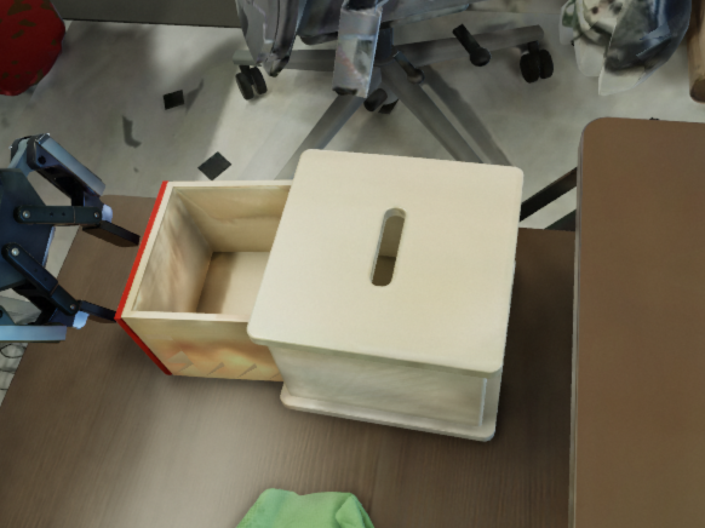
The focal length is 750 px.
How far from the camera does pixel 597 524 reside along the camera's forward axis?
35.1cm

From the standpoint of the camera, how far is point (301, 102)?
1.659 metres

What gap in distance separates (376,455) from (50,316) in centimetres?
23.7

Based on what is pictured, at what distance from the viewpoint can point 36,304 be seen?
0.508 meters

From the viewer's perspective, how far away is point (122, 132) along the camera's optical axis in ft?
5.466

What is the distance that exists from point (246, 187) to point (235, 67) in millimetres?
1291

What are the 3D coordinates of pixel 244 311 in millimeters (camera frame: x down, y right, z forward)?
(36, -82, 571)

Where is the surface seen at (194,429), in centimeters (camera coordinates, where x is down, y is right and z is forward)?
(11.8, -11.3, 53.5)

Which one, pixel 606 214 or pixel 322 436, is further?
pixel 322 436

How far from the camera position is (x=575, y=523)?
0.352 m

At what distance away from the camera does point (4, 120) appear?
1725 millimetres

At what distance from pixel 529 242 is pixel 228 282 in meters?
0.238

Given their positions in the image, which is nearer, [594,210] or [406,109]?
[594,210]

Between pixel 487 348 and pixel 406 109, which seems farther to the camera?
pixel 406 109

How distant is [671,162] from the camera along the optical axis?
459 millimetres

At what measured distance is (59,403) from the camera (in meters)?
0.557

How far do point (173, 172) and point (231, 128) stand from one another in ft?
0.528

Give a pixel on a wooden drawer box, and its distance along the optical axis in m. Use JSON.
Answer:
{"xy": [234, 260], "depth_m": 0.600}
